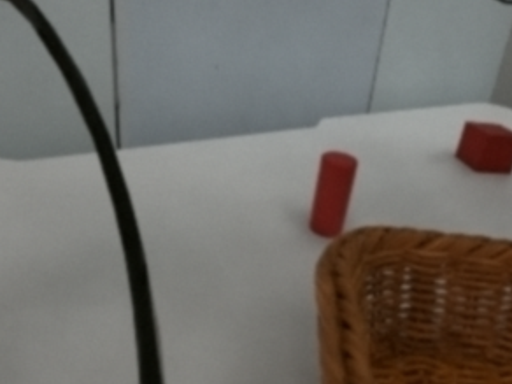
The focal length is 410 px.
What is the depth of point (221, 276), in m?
0.248
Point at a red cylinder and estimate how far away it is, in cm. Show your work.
Pixel: (337, 193)
Endpoints: (324, 236), (341, 152)
Size in the image = sqrt((341 - 324)^2 + (236 - 152)^2) = 86 px
Real size ≈ 6.3 cm
Distance from the camera = focal length * real size / size in the image = 410 * 6.3 / 86 = 30.0 cm
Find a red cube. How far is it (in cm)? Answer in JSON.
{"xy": [497, 146], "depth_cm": 45.6}
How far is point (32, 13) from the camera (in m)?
0.110
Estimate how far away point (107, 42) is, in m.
0.383
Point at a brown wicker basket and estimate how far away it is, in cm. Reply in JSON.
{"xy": [351, 348], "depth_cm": 12.8}
